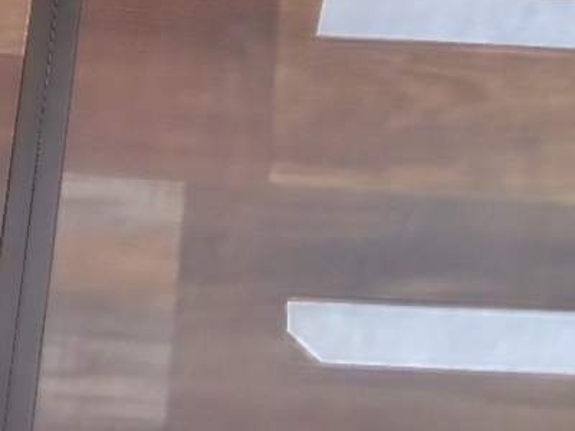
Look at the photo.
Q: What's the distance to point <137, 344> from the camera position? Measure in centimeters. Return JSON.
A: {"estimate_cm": 38.1}
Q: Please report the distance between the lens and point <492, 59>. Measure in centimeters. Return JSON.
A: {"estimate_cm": 43.9}
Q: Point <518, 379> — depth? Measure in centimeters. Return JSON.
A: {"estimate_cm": 38.4}
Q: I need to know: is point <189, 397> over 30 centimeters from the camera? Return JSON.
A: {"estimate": true}
